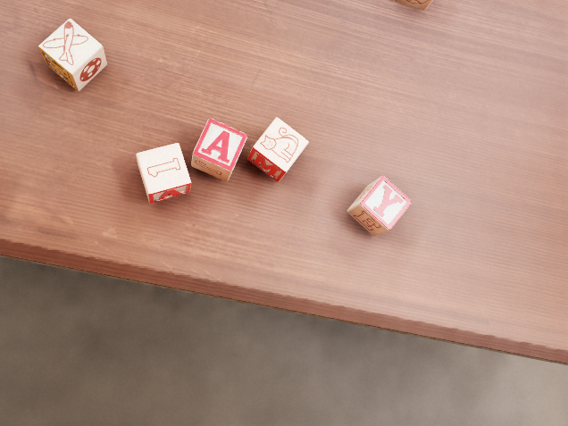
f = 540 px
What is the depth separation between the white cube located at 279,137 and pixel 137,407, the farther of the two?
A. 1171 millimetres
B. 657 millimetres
B. 657 millimetres
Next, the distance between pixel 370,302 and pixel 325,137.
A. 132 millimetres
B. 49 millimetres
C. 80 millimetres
A. 132 millimetres
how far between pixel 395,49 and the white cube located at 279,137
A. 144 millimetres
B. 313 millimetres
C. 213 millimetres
A. 144 millimetres
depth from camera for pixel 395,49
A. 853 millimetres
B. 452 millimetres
B. 452 millimetres
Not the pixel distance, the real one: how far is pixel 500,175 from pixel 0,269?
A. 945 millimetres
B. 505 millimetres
A. 945 millimetres
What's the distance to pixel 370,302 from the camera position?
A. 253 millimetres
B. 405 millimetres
B. 405 millimetres
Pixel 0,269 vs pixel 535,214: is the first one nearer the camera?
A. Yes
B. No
B. No
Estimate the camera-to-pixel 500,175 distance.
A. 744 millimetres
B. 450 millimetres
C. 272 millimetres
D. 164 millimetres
B. 450 millimetres
